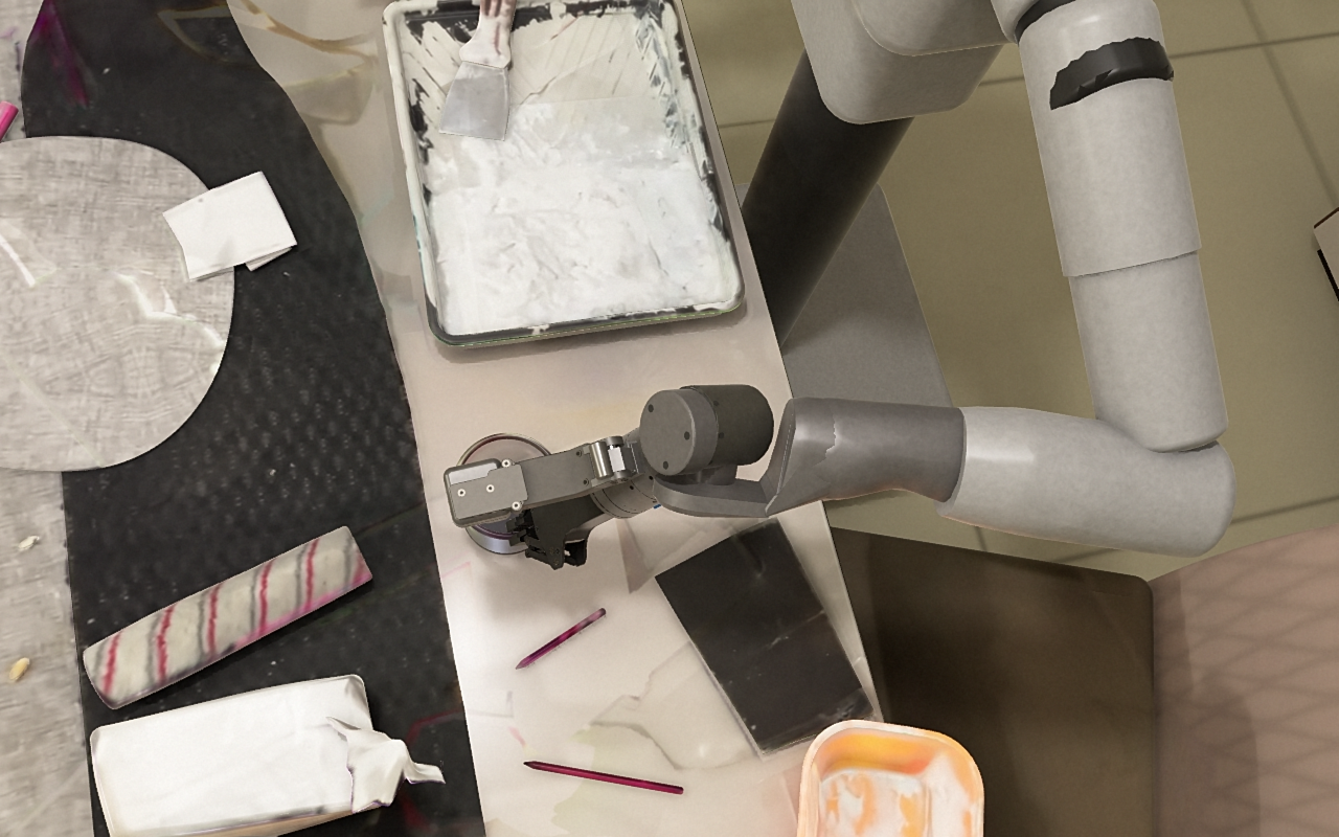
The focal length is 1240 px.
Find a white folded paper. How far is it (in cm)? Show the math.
Location: (224, 211)
Opposite edges: (183, 249), (281, 209)
Size in pixels = √((281 − 183)² + (249 − 209)²) = 106 px
Physical size ≈ 9.7 cm
Distance from the camera = focal length × physical size / size in pixels = 1240 × 9.7 / 106 = 113.5 cm
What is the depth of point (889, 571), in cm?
150.7
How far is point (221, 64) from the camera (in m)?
1.211
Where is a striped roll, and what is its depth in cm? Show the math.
Location: (282, 598)
Opposite edges: (92, 683), (359, 550)
Size in pixels = √((359 − 92)² + (683 − 550)²) = 298 px
Physical size ≈ 23.1 cm
Distance from the camera = focal length × physical size / size in pixels = 1240 × 23.1 / 298 = 96.1 cm
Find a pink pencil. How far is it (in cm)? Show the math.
Location: (634, 782)
Opposite edges: (523, 762), (683, 791)
Size in pixels = √((683 − 523)² + (791 − 762)²) = 163 px
Physical size ≈ 14.0 cm
Distance from the camera = focal length × physical size / size in pixels = 1240 × 14.0 / 163 = 106.5 cm
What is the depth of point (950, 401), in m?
1.838
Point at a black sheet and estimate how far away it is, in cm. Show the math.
Location: (775, 690)
Opposite edges: (714, 544), (812, 735)
Size in pixels = √((812 − 714)² + (735 − 544)²) = 215 px
Physical size ≈ 19.1 cm
Distance from the camera = focal length × physical size / size in pixels = 1240 × 19.1 / 215 = 110.2 cm
